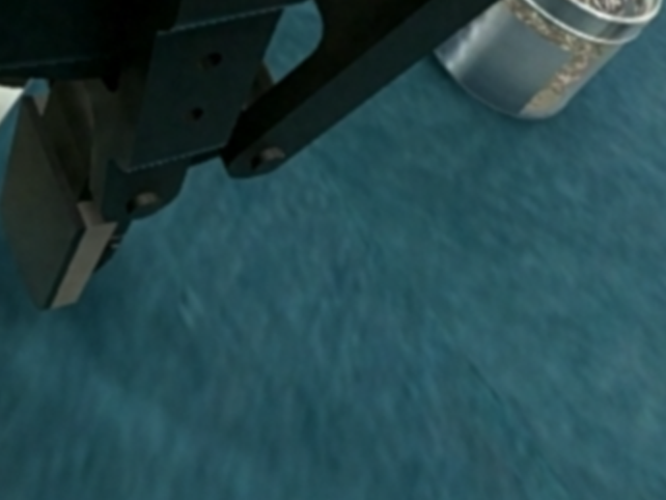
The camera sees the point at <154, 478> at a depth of fourteen centimetres.
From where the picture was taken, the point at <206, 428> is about fifteen centimetres away.
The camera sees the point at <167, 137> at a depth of eight centimetres.
